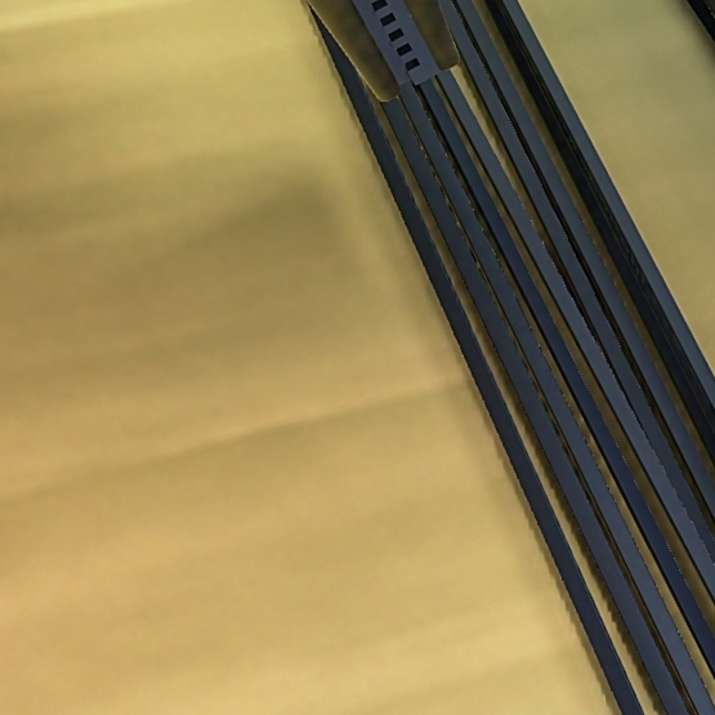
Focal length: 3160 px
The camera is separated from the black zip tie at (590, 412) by 46 centimeters.
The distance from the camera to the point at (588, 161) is 49 centimeters.
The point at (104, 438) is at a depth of 44 centimeters.
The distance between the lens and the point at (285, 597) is 43 centimeters.
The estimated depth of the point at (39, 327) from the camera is 45 centimeters.
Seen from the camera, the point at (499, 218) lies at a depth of 48 centimeters.
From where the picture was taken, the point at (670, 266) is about 49 centimeters away.
